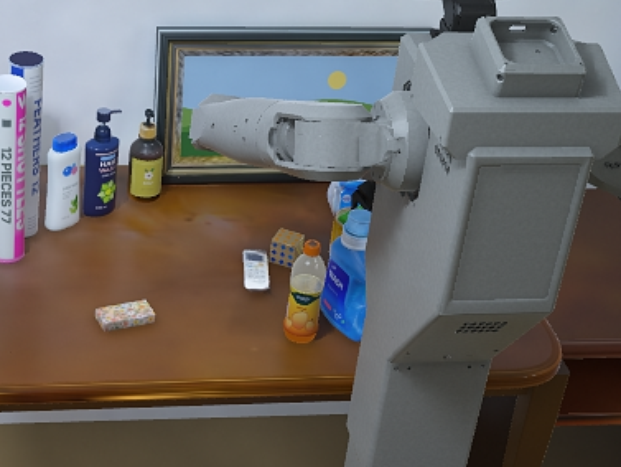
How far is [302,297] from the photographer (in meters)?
2.781

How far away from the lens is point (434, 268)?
7.251 feet

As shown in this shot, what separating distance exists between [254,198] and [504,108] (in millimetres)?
1294

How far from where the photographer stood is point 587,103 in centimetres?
207.6

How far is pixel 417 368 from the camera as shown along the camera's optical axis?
8.110 ft

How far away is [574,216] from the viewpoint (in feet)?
7.052

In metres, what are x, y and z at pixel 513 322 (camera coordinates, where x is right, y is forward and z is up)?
(0.308, 2.274, -0.136)

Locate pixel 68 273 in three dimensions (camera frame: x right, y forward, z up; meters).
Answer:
(-0.488, 2.940, -0.079)

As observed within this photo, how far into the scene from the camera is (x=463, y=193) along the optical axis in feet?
6.860

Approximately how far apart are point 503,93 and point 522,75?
0.037m

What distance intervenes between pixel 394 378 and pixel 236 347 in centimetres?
43.3

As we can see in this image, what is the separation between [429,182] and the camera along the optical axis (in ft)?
7.316

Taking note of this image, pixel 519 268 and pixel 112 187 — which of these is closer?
pixel 519 268

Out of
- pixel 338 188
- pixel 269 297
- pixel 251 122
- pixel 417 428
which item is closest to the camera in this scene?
pixel 251 122

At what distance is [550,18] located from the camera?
6.974ft

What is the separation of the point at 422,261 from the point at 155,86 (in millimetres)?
1103

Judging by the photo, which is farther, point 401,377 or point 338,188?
point 338,188
